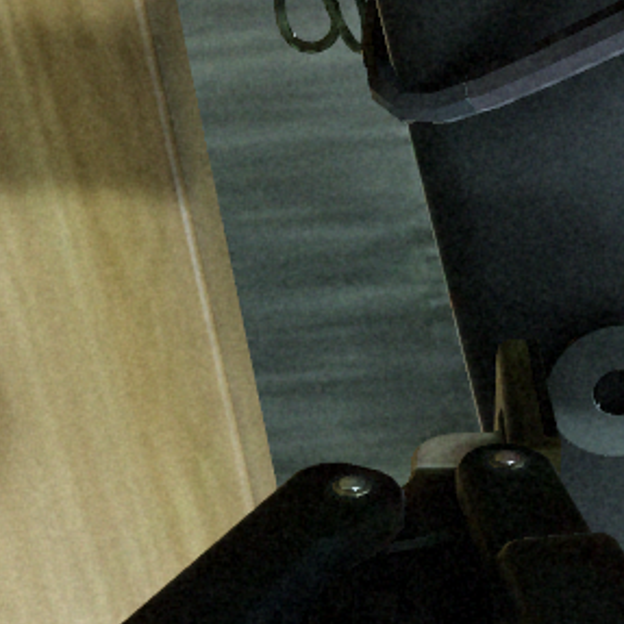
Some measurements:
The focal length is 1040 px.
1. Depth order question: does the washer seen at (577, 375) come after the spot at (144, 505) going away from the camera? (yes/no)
No.
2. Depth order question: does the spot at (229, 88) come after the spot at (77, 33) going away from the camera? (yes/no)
Yes.
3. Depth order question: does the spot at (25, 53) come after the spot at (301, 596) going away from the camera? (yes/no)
Yes.
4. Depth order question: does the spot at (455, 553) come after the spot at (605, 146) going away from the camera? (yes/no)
No.
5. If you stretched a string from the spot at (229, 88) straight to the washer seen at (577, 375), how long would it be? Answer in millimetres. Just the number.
821
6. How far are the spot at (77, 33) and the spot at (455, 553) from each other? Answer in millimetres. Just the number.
174
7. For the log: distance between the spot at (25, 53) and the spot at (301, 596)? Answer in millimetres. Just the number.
184
